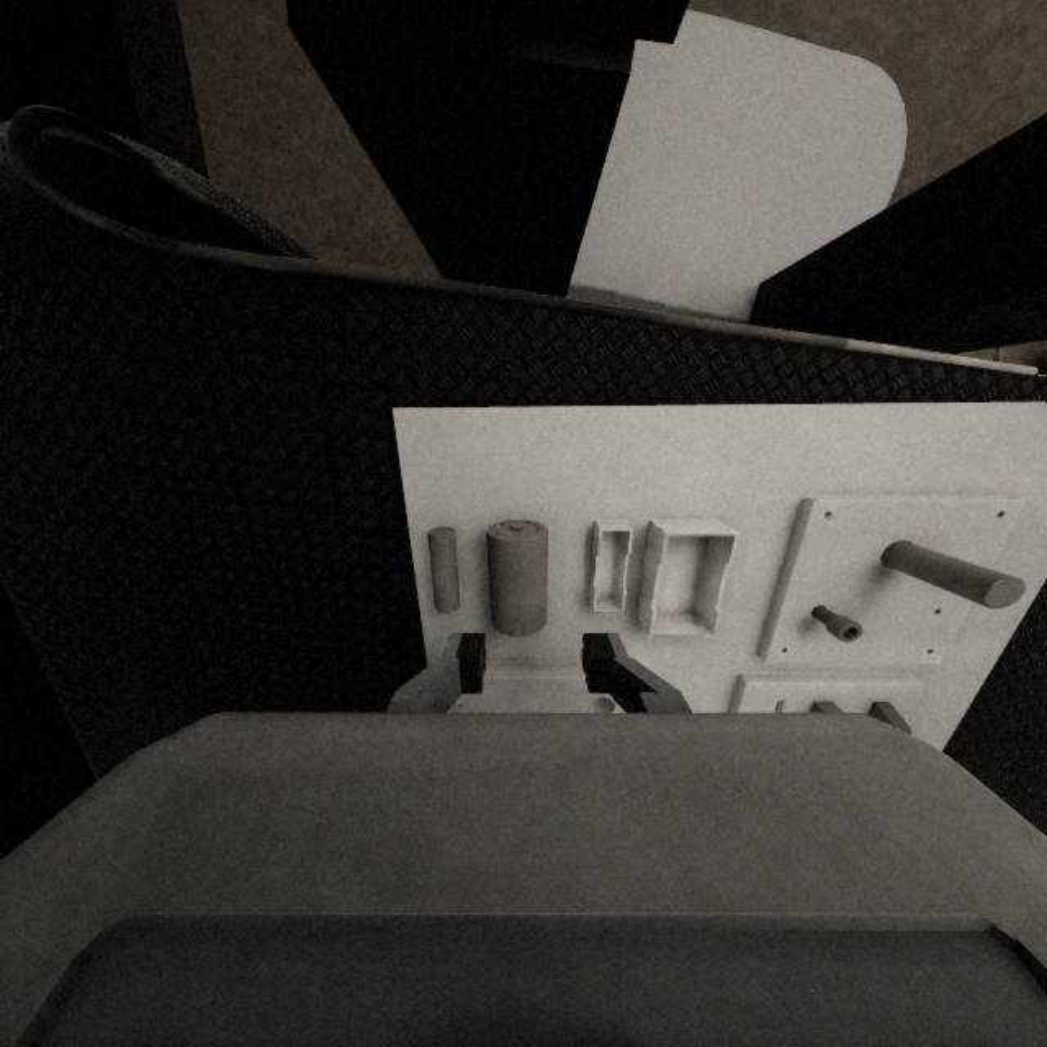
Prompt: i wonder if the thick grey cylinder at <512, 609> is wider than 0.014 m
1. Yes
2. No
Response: 1.

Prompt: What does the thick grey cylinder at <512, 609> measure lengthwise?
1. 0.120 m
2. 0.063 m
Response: 2.

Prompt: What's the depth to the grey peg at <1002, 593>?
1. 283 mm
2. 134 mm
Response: 2.

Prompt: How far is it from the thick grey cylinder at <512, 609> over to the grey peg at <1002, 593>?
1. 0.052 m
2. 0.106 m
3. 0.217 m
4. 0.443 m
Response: 3.

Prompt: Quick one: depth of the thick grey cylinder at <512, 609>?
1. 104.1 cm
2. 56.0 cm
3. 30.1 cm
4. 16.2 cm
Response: 4.

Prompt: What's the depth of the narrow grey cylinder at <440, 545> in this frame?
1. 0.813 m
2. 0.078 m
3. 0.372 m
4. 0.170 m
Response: 4.

